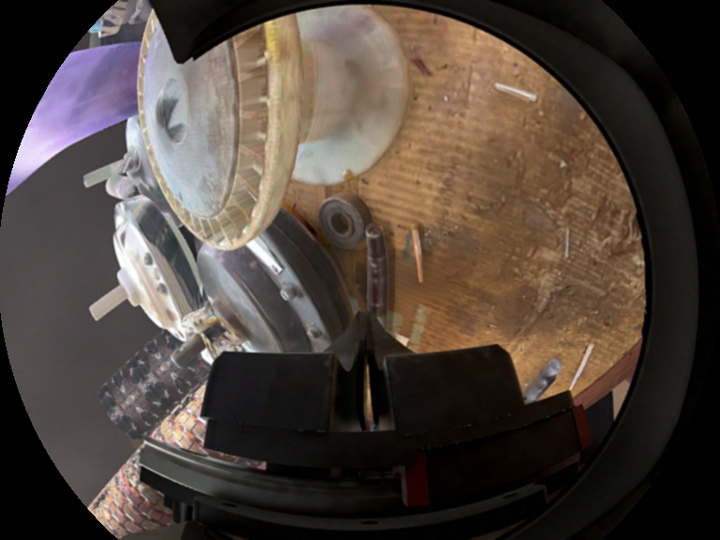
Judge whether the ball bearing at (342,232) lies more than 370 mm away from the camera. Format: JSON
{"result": false}

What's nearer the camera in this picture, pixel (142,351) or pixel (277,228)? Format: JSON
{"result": "pixel (277,228)"}

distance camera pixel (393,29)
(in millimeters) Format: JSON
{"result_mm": 77}

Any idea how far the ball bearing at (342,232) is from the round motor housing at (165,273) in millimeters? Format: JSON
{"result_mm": 149}

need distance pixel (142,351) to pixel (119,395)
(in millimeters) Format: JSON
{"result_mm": 91}

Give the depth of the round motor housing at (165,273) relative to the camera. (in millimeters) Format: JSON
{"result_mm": 159}

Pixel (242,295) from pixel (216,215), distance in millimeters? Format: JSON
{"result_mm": 85}

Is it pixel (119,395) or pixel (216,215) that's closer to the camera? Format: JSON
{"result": "pixel (216,215)"}

